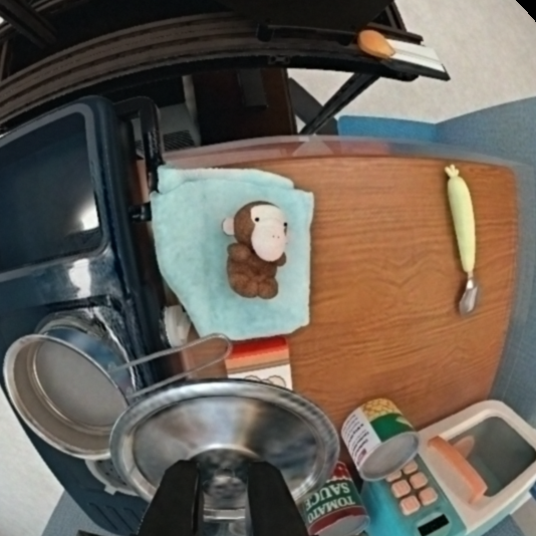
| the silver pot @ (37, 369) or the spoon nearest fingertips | The silver pot |
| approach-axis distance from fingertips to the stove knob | 9 centimeters |
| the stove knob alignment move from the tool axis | 3 centimeters to the left and 3 centimeters up |
